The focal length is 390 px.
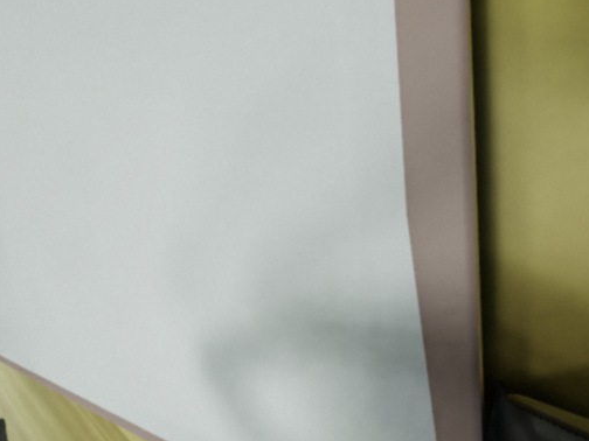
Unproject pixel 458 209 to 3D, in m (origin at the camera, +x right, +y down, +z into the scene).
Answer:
(0.027, -0.002, 0.071)

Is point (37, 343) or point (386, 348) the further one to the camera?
point (37, 343)

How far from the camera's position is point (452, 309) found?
0.243 ft

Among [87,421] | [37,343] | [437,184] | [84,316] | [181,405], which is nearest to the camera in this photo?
[437,184]

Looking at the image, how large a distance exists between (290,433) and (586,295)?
6.5 cm

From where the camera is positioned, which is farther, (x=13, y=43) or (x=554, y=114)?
(x=13, y=43)

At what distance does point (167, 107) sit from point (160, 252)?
1.58 inches

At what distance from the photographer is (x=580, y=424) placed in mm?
65

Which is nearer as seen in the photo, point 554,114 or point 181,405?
point 554,114

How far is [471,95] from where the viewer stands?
0.071m

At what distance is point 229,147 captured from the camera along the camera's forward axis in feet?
0.301

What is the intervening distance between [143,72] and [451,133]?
0.080 meters

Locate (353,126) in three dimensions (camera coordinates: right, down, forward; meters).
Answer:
(0.010, -0.017, 0.076)

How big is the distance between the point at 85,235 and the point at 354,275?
100mm

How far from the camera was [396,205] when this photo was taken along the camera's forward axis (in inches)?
3.00

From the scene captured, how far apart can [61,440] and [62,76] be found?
203mm

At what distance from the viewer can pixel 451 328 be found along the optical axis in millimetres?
75

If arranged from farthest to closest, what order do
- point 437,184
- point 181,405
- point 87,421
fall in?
point 87,421 → point 181,405 → point 437,184

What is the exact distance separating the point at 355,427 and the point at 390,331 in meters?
0.022

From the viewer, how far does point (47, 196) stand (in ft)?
0.470

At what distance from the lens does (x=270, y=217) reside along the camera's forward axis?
0.088 meters

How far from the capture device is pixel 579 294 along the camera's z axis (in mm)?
76

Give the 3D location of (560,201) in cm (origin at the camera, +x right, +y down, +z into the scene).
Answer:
(4.5, -0.3, 7.5)
